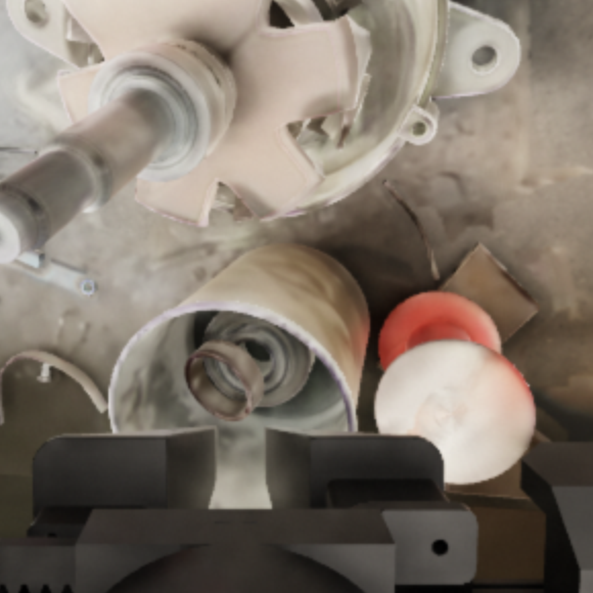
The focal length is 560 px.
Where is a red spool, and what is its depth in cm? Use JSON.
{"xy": [493, 412], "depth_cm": 19.7}
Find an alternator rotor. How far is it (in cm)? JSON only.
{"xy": [260, 43], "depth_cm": 15.6}
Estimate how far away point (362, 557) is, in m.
0.083
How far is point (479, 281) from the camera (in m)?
0.252
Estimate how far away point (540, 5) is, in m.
0.229
